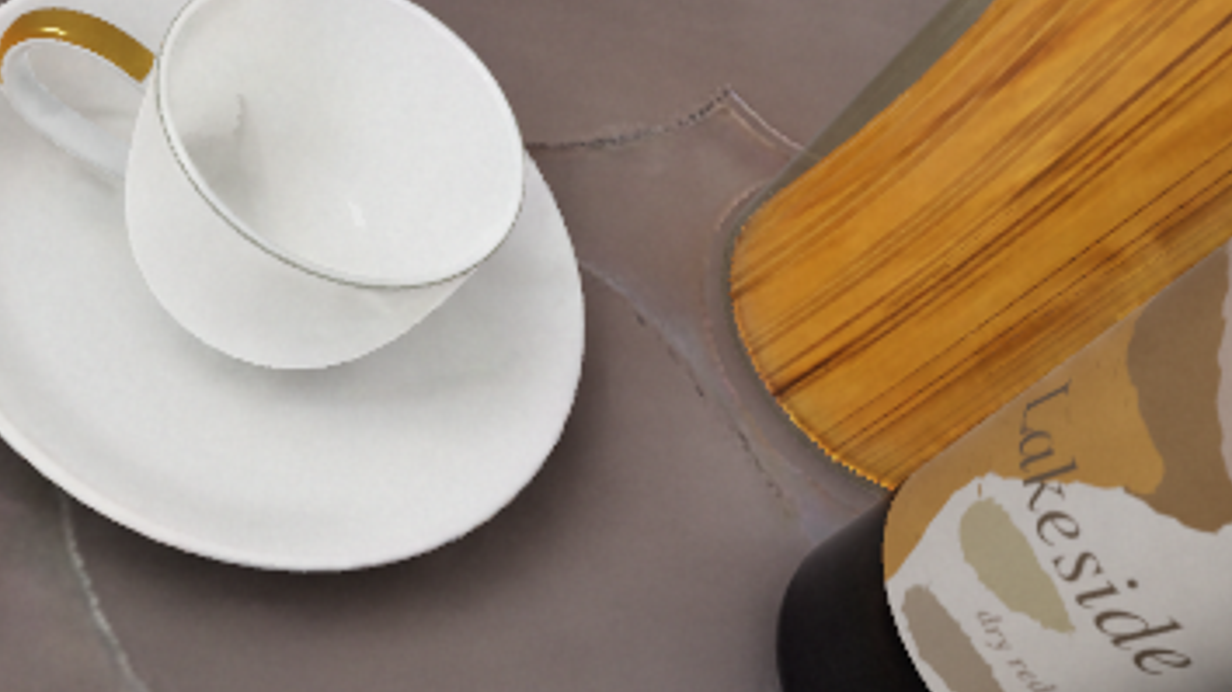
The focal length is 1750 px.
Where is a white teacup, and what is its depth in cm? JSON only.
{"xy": [311, 95], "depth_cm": 37.2}
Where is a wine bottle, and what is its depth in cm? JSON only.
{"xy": [1157, 551], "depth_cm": 29.5}
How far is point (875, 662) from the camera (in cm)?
35.0
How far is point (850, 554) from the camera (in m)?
0.367
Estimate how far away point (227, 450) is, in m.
0.343
